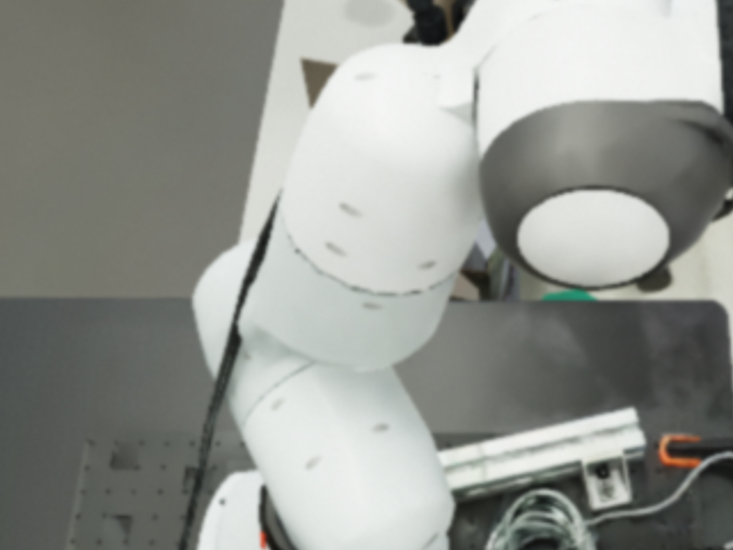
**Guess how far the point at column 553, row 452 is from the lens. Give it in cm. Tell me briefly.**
Roughly 122 centimetres from the viewpoint.

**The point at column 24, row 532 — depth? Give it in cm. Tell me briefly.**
That's 130 centimetres.

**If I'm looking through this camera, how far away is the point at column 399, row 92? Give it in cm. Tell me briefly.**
65 centimetres from the camera.

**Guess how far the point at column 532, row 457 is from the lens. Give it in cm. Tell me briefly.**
122 centimetres or so.

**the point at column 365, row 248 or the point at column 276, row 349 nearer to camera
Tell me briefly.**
I'd say the point at column 365, row 248.

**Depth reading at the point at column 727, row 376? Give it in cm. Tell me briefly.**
The depth is 130 centimetres.

